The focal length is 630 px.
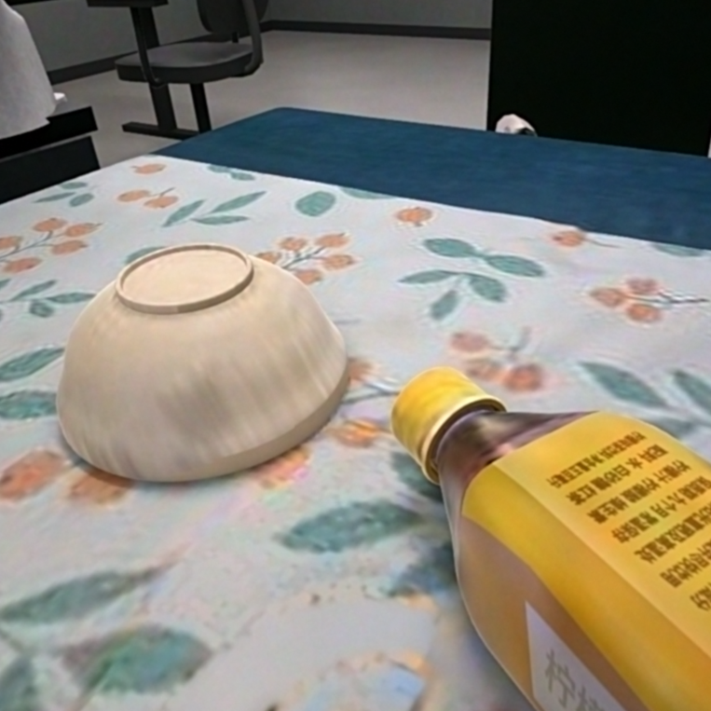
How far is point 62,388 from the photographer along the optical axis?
0.25 m

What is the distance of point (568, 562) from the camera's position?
124 mm

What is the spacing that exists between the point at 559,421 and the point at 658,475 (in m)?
0.03

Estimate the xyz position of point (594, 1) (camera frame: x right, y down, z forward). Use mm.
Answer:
(389, -576, 1014)

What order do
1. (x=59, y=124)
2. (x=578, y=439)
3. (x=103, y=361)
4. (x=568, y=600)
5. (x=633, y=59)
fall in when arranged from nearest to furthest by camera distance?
(x=568, y=600)
(x=578, y=439)
(x=103, y=361)
(x=59, y=124)
(x=633, y=59)

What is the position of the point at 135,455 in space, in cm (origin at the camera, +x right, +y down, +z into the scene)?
(-7.6, 3.5, 22.3)

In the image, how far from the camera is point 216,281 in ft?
0.79

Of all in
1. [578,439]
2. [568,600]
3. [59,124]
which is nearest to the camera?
[568,600]

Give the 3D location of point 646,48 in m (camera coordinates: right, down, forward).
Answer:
(0.488, -0.514, 1.042)

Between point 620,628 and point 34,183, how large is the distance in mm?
621

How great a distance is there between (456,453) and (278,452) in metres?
0.08

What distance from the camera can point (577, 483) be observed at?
0.457 feet

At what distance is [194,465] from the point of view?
222 millimetres

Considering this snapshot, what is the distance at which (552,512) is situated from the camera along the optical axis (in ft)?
0.44

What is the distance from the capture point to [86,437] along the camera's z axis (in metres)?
0.23

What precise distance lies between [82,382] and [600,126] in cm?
111.2

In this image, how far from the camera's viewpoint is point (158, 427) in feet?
0.72

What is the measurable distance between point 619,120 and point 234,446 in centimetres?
111.1

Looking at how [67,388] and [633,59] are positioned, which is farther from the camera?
[633,59]

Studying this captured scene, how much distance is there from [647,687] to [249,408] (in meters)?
0.15

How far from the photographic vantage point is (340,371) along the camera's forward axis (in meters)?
0.26

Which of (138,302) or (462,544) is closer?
(462,544)

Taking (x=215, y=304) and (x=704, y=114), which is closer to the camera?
(x=215, y=304)
